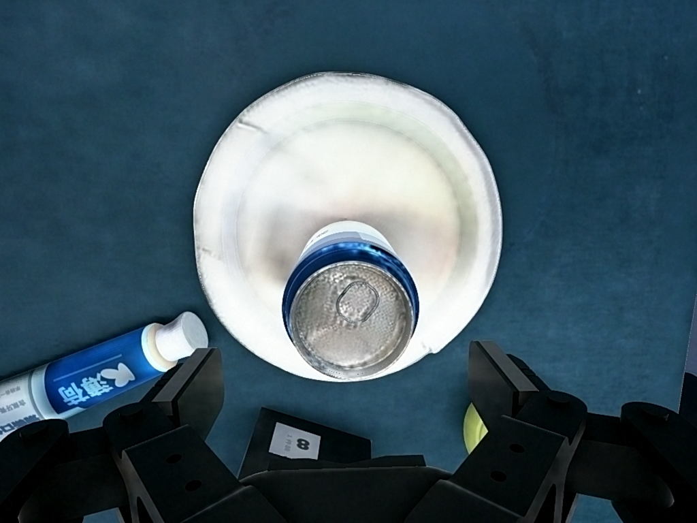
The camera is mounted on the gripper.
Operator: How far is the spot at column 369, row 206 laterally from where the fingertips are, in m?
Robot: For the fingers to line up with the spot at column 369, row 206, the hand should shift 0.017 meters right.
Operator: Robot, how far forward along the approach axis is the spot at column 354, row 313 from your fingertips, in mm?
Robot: The fingertips would draw level with the spot at column 354, row 313 after a forward move of 35 millimeters.
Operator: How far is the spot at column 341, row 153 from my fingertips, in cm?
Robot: The distance from the fingertips to the spot at column 341, row 153 is 16.5 centimeters.
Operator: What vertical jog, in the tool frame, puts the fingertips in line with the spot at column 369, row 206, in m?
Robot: For the arm to point straight at the spot at column 369, row 206, its up/down shift in the end effector's frame is 0.045 meters up.
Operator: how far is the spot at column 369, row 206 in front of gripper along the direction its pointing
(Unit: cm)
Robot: Along where the gripper points, the separation between its tips and the spot at column 369, row 206 is 14.4 centimeters.
